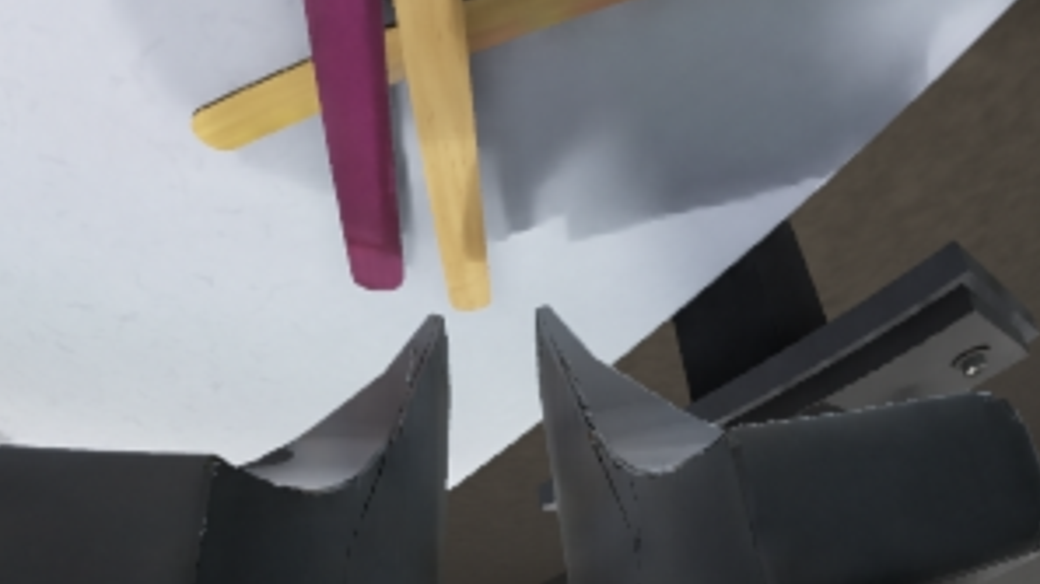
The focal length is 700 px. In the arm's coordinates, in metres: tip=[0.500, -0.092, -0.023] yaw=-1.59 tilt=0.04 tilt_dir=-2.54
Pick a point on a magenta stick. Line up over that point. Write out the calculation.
Magenta stick: at (337, 36)
Where the gripper would land: (481, 231)
Offset right in the picture ≈ -0.021 m
Offset up in the picture ≈ 0.056 m
Picture right, in the arm's axes = (cos(yaw), sin(yaw)) = (cos(-1.59), sin(-1.59)) = (-0.019, -1.000)
Picture up, in the arm's axes = (-sin(yaw), cos(yaw)) = (1.000, -0.019)
Move = offset right × picture right + offset up × picture up = -0.021 × (-0.019, -1.000) + 0.056 × (1.000, -0.019) = (0.056, 0.020) m
Goal = tip + move = (0.500, -0.092) + (0.056, 0.020) = (0.556, -0.072) m
Distance to move = √(0.056² + 0.020²) = 0.059 m
Lined up before moving (within 0.02 m)? 0.059 ≥ 0.02, so no
